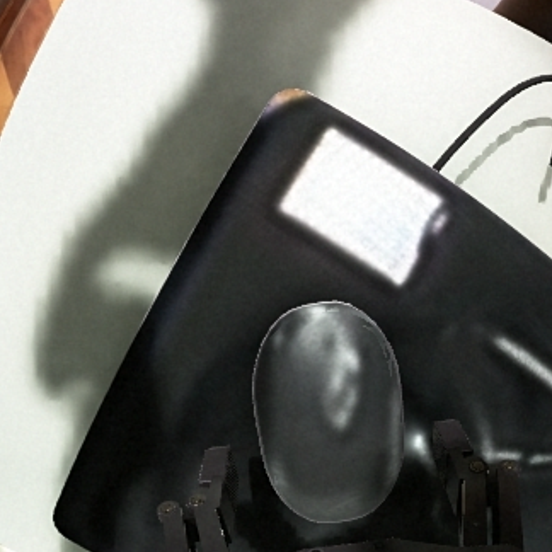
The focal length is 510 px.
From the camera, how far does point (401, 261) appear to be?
0.21 m

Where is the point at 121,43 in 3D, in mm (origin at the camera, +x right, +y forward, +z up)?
(-85, 254, 131)

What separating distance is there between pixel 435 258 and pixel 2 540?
31.5 cm

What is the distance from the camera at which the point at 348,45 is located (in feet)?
0.82

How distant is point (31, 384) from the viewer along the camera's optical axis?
0.867 feet

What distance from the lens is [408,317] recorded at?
20.7 cm

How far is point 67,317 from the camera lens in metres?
0.26

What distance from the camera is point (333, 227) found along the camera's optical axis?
0.21 m

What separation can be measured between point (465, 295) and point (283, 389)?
88mm

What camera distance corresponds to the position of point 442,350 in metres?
0.21

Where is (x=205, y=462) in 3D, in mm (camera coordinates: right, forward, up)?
(-24, 158, -61)

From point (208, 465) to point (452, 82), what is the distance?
0.22 metres

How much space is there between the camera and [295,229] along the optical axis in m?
0.21

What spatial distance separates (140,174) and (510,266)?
0.609ft

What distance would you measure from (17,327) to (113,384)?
0.298ft

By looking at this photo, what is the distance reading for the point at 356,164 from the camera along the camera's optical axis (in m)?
0.20

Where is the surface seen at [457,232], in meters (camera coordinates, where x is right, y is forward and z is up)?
(0.076, 0.205, 0.020)
